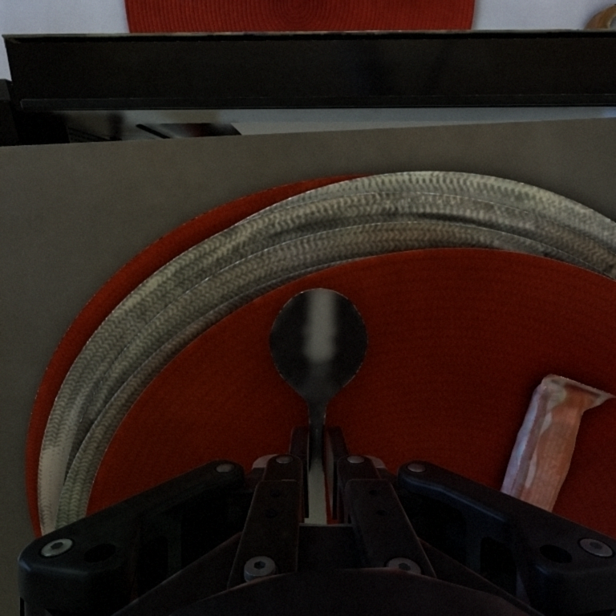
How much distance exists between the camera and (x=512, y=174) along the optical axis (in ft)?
0.591

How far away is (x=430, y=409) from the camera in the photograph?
19.6 centimetres

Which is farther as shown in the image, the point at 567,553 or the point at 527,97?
the point at 527,97

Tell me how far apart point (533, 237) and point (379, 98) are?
93mm

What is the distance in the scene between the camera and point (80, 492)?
0.206 meters

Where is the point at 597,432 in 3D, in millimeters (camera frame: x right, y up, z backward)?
(145, -63, -198)

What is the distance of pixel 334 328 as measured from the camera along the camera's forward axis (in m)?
0.148

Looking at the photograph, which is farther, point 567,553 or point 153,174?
point 153,174

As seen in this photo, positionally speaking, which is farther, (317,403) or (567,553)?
(317,403)

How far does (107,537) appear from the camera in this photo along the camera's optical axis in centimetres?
8.6

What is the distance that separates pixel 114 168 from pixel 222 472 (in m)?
0.144

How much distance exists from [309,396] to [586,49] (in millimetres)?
191

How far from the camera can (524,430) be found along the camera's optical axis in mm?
194

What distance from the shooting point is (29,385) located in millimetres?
210

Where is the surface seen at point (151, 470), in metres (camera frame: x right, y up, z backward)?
(-0.079, -0.083, -0.200)

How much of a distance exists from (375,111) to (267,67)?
2.07 inches

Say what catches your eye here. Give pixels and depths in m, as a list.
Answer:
- silver spoon (331, 333): 0.150 m
- snack packet (553, 433): 0.187 m

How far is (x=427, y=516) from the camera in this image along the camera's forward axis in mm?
116
